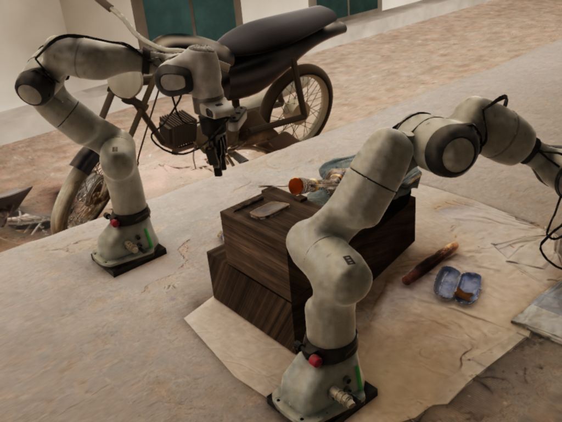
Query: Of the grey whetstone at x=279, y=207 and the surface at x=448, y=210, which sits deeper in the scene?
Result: The surface at x=448, y=210.
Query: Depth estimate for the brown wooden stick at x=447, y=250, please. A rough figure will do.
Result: 1.9m.
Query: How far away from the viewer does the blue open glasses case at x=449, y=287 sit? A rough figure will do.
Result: 1.8m.
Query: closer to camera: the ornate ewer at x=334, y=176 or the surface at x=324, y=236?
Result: The surface at x=324, y=236.
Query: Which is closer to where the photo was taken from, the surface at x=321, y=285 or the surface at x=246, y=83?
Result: The surface at x=321, y=285.
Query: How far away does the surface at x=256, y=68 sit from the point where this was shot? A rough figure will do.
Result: 3.1m.
